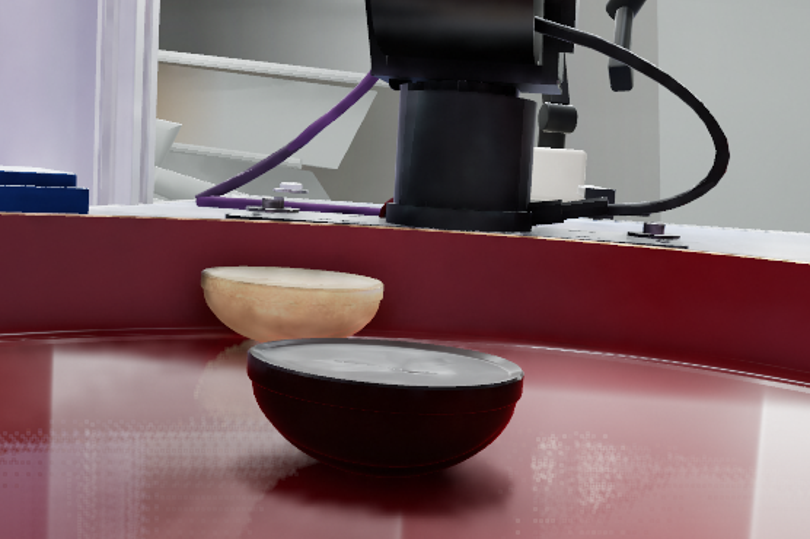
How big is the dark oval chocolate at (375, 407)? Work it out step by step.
Real size ≈ 3.3 cm
Edge pixels: (255, 398), (511, 418)
Size in pixels = √((511 − 255)² + (418 − 398)²) = 257 px
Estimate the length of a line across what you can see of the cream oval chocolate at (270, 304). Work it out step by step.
Real size ≈ 3.7 cm
Edge pixels: (206, 304), (378, 304)
Size in pixels = 378 − 206 = 172 px
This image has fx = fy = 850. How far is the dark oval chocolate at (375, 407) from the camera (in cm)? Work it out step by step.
Depth = focal length × real size ÷ size in pixels = 850 × 3.3 ÷ 257 = 10.9 cm
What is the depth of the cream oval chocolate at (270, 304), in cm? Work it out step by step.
Depth = focal length × real size ÷ size in pixels = 850 × 3.7 ÷ 172 = 18.3 cm
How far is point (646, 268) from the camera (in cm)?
20.2
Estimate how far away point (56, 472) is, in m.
0.105
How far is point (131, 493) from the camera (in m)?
0.101
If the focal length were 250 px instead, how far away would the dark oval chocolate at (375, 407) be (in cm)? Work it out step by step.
Depth = focal length × real size ÷ size in pixels = 250 × 3.3 ÷ 257 = 3.2 cm
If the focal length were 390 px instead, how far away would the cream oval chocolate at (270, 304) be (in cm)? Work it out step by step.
Depth = focal length × real size ÷ size in pixels = 390 × 3.7 ÷ 172 = 8.4 cm
